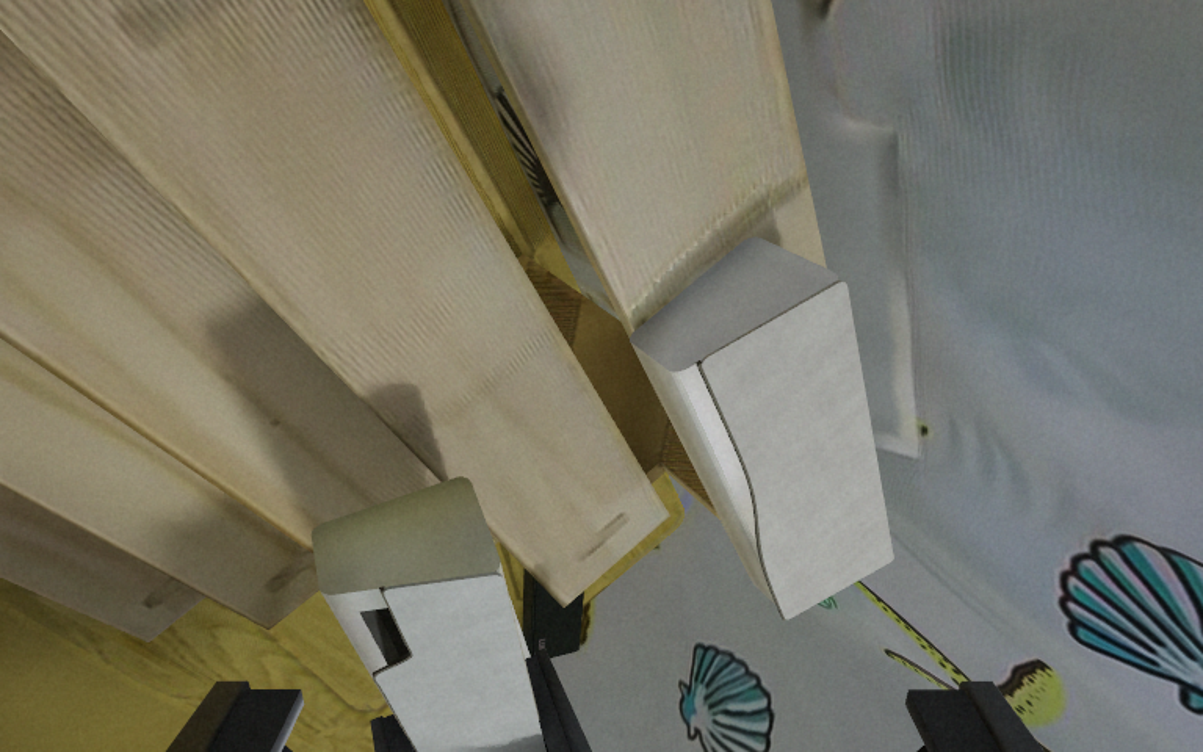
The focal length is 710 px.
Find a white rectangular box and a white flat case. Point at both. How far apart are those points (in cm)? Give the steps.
White rectangular box: at (765, 437), depth ≈ 20.8 cm
White flat case: at (400, 613), depth ≈ 19.8 cm
Offset across the image ≈ 11.5 cm
Depth offset = 20.8 − 19.8 = 1.0 cm
Distance = √(offset across the image² + depth offset²) = √(11.5² + 1.0²) = 11.5 cm
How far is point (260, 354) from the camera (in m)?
0.26
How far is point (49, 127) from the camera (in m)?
0.20
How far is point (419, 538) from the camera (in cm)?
20.2
